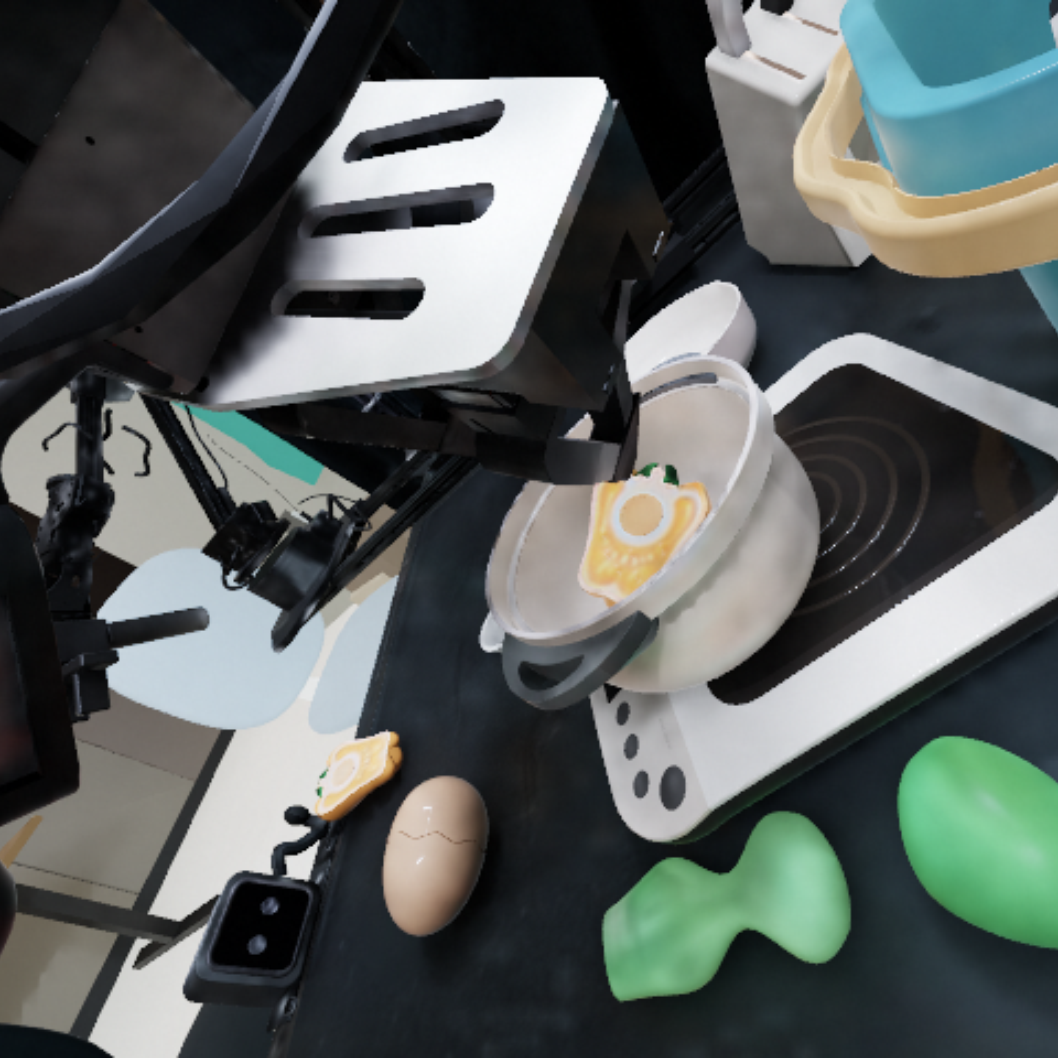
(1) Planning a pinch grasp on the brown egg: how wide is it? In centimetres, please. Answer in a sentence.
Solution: The real-world width of the brown egg is close to 4.1 cm.
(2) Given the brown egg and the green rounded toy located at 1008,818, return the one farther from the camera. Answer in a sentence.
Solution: Between the brown egg and the green rounded toy located at 1008,818, the greater distance from the camera belongs to the brown egg.
